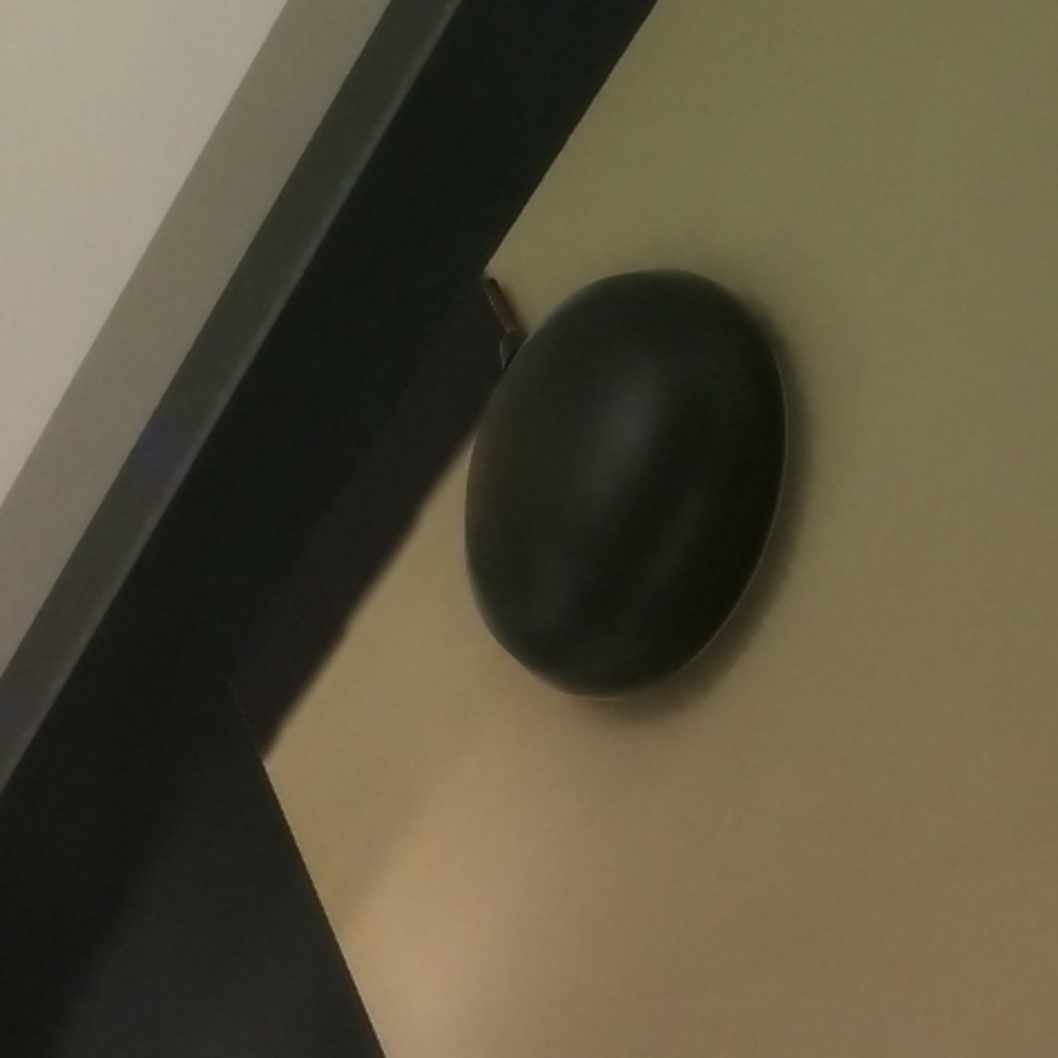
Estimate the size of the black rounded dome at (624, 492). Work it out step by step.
Actual size ≈ 8.4 cm
Edges: (608, 700), (643, 270)
Size in the image = sqrt((643 - 608)^2 + (700 - 270)^2) = 431 px
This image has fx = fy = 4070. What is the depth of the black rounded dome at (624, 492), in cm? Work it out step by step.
Depth = focal length * actual size / size in the image = 4070 * 8.4 / 431 = 79.3 cm
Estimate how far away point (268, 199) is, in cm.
89.1
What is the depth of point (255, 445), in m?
2.347
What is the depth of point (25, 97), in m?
0.953
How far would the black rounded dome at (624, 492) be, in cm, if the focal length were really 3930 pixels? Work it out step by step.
Depth = focal length * actual size / size in the image = 3930 * 8.4 / 431 = 76.6 cm
